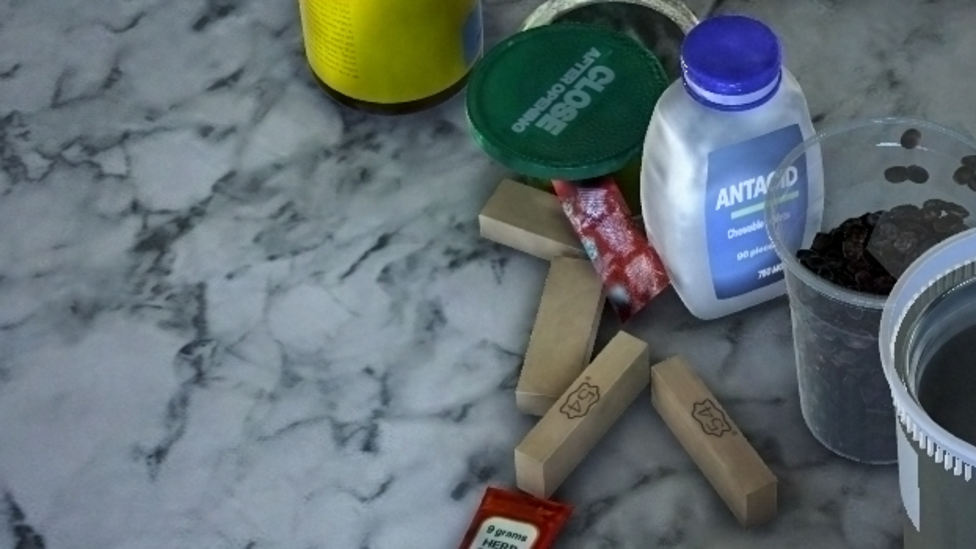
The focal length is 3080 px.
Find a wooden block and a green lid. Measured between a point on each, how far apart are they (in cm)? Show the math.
Wooden block: at (565, 298), depth ≈ 129.1 cm
Green lid: at (537, 107), depth ≈ 129.3 cm
Offset across the image ≈ 8.1 cm
Depth offset = 129.3 - 129.1 = 0.2 cm
Straight-line distance = √(offset across the image² + depth offset²) = √(8.1² + 0.2²) = 8.1 cm
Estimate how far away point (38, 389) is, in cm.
128.4
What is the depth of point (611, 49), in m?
1.315
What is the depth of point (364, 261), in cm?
132.7
